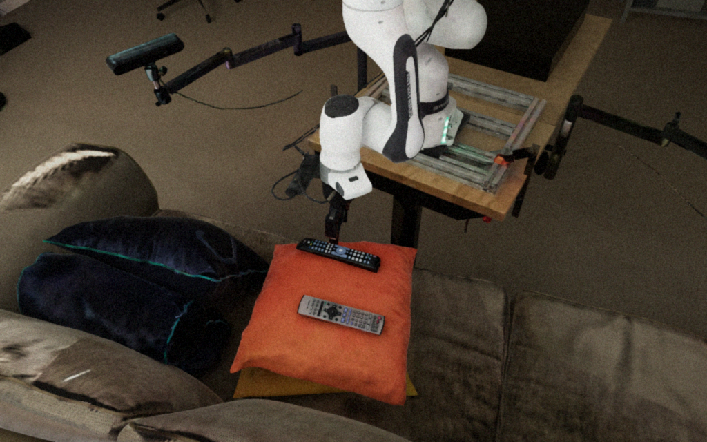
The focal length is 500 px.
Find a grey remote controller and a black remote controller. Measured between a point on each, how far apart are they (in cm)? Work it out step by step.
Grey remote controller: at (371, 322), depth: about 111.9 cm
Black remote controller: at (375, 264), depth: about 123.0 cm
Difference in the image plane: about 12.0 cm
Depth difference = 123.0 - 111.9 = 11.1 cm
Straight-line distance = sqrt(difference in the image plane^2 + depth difference^2) = sqrt(12.0^2 + 11.1^2) = 16.3 cm
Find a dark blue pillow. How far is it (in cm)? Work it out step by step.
Location: (203, 246)
Edges: (95, 219), (258, 287)
Apparent size = sqrt((258 - 95)^2 + (287 - 219)^2) = 177 px
True size: about 44.4 cm
Distance from the camera = focal length * true size / apparent size = 500 * 44.4 / 177 = 125.4 cm
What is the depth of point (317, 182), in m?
2.469
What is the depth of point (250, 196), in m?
2.412
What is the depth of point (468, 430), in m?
1.153
